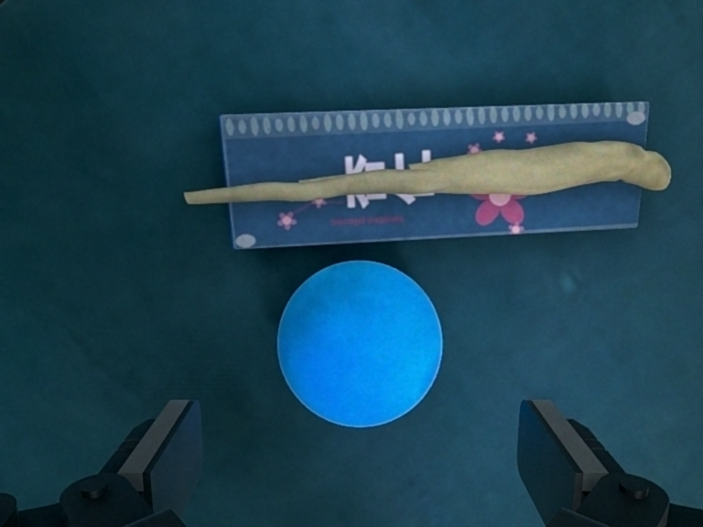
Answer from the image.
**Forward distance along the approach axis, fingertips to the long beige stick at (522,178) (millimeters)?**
Roughly 58 mm.

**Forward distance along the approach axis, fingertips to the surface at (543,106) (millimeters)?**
Roughly 72 mm.

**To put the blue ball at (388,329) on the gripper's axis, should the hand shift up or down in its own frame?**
Up.

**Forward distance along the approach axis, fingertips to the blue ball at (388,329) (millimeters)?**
Roughly 35 mm.

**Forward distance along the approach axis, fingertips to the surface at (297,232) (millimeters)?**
Roughly 65 mm.

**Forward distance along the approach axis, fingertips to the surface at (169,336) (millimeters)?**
Roughly 87 mm.

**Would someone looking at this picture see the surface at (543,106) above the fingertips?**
Yes.

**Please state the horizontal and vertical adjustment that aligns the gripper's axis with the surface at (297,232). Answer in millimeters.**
Left: 23 mm; up: 44 mm.

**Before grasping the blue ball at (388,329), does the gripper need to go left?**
no

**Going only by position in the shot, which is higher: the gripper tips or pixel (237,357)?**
Pixel (237,357).

